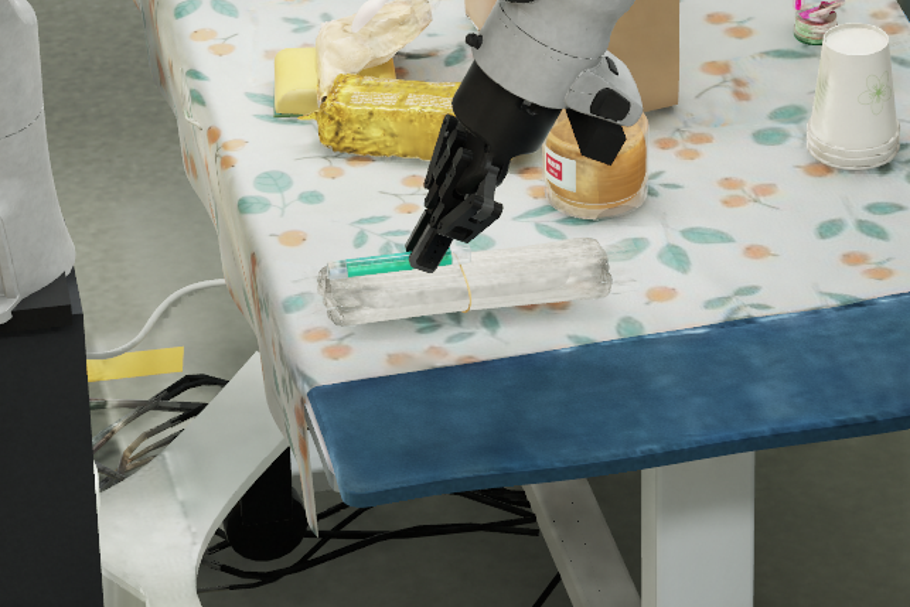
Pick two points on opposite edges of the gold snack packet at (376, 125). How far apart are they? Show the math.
Real size: about 6.4 cm
Endpoints: (374, 156), (380, 79)
Size in pixels = sqrt((380 - 374)^2 + (156 - 79)^2) = 77 px
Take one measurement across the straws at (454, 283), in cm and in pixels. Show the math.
Real size: about 25.9 cm
Endpoints: (301, 301), (636, 263)
Size in pixels = sqrt((636 - 301)^2 + (301 - 263)^2) = 337 px
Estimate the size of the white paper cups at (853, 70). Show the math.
Real size: about 10.5 cm
Endpoints: (853, 22), (853, 152)
Size in pixels = 152 - 22 = 130 px
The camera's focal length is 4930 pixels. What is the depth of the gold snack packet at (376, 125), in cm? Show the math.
Distance = focal length * real size / size in pixels = 4930 * 6.4 / 77 = 409.8 cm
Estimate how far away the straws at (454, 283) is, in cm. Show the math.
Distance = focal length * real size / size in pixels = 4930 * 25.9 / 337 = 378.9 cm
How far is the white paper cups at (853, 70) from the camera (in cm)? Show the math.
Distance = focal length * real size / size in pixels = 4930 * 10.5 / 130 = 398.2 cm
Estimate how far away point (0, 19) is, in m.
3.700
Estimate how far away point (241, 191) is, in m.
3.960
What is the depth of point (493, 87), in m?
3.615
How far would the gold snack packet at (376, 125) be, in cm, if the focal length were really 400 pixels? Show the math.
Distance = focal length * real size / size in pixels = 400 * 6.4 / 77 = 33.2 cm
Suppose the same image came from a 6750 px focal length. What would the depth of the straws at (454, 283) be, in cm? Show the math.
Distance = focal length * real size / size in pixels = 6750 * 25.9 / 337 = 518.8 cm
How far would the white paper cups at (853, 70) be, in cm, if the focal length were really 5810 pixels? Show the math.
Distance = focal length * real size / size in pixels = 5810 * 10.5 / 130 = 469.3 cm
